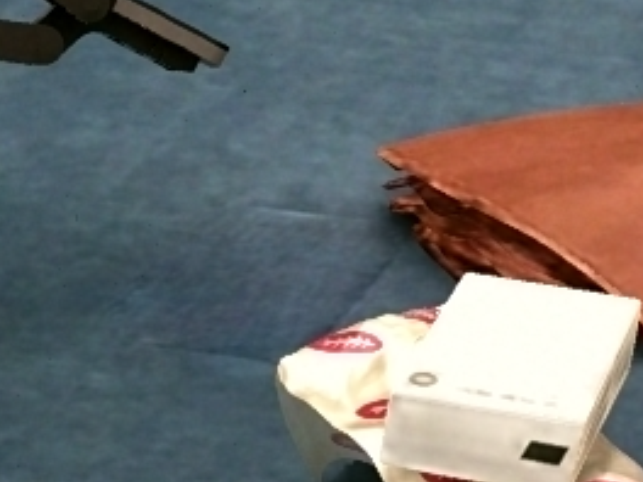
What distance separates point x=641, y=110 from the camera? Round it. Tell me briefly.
I'd say 126 cm.
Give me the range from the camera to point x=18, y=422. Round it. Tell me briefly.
Roughly 117 cm.
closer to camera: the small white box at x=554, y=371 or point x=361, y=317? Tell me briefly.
The small white box at x=554, y=371 sits closer.
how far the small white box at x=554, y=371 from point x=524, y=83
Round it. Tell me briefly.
Close to 32 cm.
